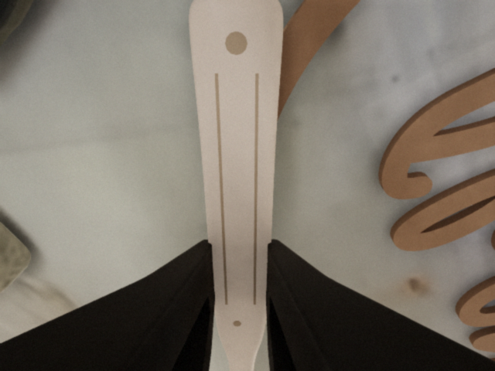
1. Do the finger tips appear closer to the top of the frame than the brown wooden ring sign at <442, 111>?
no
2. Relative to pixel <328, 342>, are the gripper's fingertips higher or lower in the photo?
higher
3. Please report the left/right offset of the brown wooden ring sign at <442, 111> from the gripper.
5.5 centimeters to the right
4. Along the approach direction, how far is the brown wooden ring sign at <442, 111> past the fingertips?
2.0 centimeters
